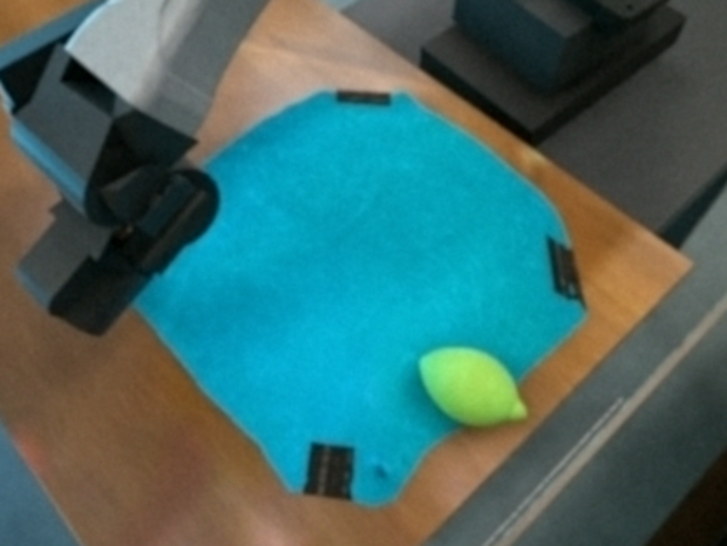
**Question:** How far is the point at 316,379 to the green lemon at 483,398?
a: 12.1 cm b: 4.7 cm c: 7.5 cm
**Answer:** a

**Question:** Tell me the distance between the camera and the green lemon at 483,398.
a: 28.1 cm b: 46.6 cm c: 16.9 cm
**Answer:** b

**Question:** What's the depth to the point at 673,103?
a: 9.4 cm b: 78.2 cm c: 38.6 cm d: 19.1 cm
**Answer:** b

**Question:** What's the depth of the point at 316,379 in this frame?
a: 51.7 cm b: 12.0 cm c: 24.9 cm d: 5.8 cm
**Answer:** a

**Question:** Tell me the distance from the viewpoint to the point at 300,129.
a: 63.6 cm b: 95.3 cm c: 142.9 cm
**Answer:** a

